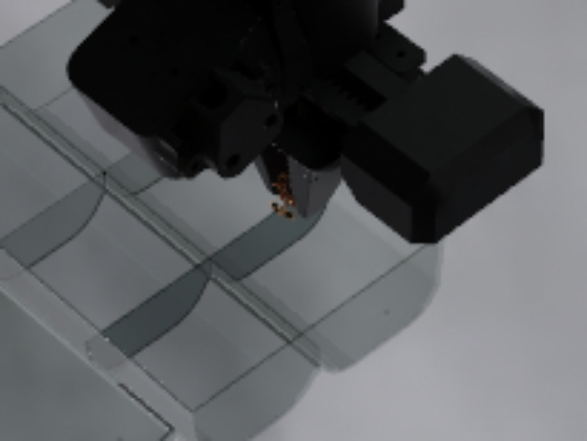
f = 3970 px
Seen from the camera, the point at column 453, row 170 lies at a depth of 1.29 m.
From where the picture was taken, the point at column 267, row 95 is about 1.28 m away.
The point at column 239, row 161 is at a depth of 1.28 m.
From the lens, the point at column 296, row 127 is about 1.34 m away.
